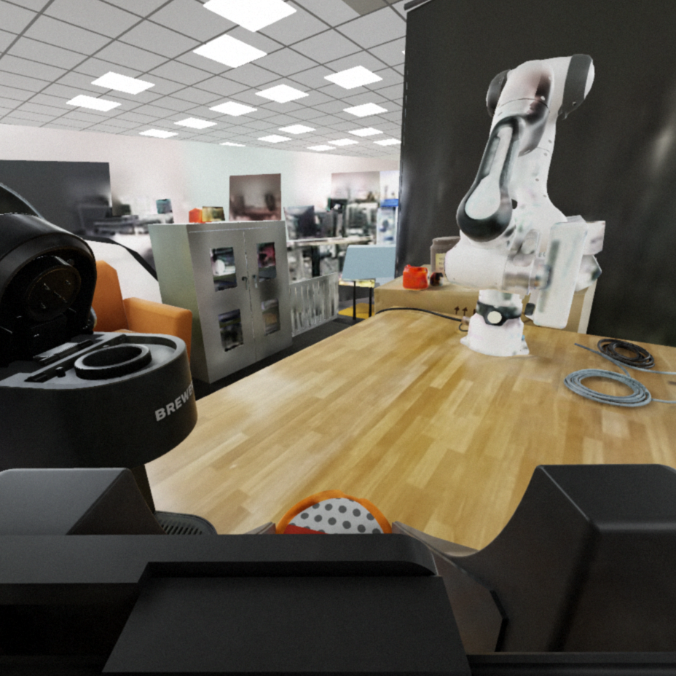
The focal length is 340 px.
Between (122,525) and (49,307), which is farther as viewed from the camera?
(49,307)

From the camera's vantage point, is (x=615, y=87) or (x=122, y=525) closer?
(x=122, y=525)

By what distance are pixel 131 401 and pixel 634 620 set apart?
0.941 ft

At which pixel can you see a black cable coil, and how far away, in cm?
(618, 342), 101.2 cm

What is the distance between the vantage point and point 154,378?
0.265 m

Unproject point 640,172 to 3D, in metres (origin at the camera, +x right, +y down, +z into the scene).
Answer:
(1.226, -0.673, 1.408)

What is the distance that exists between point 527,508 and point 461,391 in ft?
2.562

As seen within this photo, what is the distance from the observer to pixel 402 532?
0.122m

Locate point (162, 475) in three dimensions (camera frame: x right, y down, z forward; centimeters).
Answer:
(-28.0, 21.9, 53.7)

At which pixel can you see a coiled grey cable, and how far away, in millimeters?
[580, 374], 844 millimeters

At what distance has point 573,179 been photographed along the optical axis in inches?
60.78

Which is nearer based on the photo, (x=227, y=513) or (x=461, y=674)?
(x=461, y=674)

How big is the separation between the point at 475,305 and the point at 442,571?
1430mm

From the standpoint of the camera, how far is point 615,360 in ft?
2.934

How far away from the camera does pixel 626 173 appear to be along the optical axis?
1.437 m

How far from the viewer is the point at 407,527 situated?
12.5 cm

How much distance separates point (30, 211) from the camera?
30.6cm

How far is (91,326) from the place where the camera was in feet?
1.112

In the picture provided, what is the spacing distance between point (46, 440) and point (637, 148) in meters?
2.011
